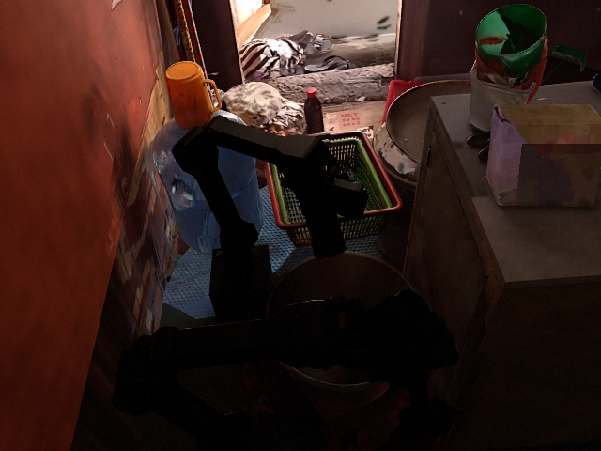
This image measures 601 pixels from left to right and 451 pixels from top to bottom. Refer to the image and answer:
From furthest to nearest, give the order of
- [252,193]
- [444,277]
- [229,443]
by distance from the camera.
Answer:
[252,193] → [444,277] → [229,443]

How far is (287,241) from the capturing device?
60.17 inches

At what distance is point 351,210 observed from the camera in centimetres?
85.9

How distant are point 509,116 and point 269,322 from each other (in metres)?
0.42

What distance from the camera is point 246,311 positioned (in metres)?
1.25

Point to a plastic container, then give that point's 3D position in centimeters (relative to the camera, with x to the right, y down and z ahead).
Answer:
(484, 101), at (28.8, -19.5, 79.5)

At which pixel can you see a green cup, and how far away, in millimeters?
(508, 49), 813 millimeters

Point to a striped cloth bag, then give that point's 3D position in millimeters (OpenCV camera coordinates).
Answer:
[254, 57], at (-178, -641, 1940)

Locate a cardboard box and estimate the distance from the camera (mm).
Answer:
[540, 147], 687 mm

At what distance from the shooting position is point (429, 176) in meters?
0.97

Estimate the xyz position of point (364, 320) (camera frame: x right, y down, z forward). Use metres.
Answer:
(0.076, 0.113, 0.600)

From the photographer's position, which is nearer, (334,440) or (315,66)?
(334,440)

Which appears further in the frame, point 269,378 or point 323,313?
point 269,378

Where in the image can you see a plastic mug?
(189,88)

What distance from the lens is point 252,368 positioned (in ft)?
3.94

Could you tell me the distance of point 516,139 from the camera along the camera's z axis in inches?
27.01

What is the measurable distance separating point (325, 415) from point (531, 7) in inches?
35.73

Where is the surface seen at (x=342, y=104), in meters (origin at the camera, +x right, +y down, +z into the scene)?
(0.163, -0.470, 1.976)

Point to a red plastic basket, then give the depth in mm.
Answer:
(363, 136), 1269 mm

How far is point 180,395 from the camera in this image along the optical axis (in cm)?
71.9

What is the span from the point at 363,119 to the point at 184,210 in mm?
850

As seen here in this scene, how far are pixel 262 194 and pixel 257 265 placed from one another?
18.77 inches

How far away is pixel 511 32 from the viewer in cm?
79.3
